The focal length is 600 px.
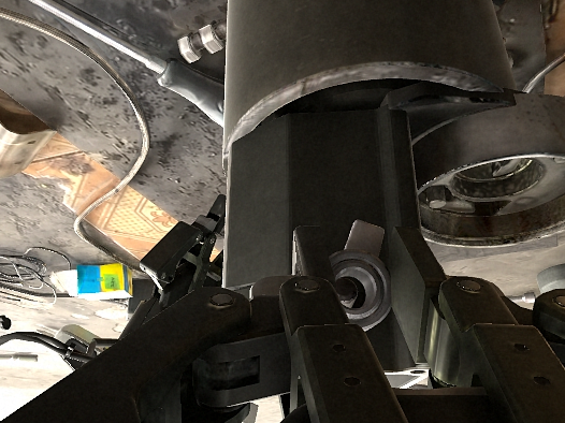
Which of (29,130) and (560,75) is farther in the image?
(29,130)

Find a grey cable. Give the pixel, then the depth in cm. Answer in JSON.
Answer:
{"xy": [5, 15], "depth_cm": 35.5}

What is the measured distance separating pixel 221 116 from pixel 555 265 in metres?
0.56

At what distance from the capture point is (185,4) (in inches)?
15.63

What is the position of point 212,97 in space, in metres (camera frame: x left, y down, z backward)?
(0.052, -0.084, -0.442)

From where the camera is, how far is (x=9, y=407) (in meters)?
1.73

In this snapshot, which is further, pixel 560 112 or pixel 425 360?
pixel 560 112

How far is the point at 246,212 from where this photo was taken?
9.36 inches

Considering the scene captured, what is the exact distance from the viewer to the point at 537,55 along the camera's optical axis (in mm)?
446

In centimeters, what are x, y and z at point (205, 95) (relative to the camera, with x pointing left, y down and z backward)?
(5.6, -8.5, -44.1)

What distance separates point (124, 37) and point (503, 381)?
0.39m

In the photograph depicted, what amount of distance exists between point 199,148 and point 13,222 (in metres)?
0.29

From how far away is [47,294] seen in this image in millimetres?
866

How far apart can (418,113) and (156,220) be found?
0.50 metres

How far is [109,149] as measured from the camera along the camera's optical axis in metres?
0.54

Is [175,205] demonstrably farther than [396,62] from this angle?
Yes

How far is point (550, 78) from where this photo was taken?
47.7cm

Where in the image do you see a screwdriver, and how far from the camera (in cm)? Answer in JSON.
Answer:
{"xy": [174, 79], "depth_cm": 42.8}

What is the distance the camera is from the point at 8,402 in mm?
1660
